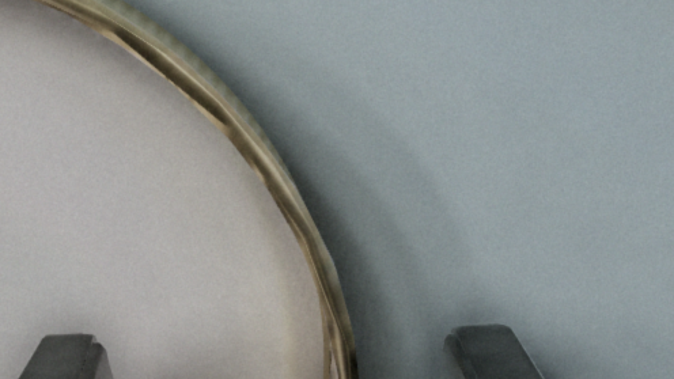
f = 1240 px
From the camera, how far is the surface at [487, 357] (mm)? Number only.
102
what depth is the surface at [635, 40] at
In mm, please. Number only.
109
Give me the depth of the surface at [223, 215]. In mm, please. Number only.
112
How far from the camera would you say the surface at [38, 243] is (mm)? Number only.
112
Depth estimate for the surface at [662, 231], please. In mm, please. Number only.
117
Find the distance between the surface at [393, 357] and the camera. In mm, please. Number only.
121
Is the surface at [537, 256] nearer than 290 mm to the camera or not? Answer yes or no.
Yes
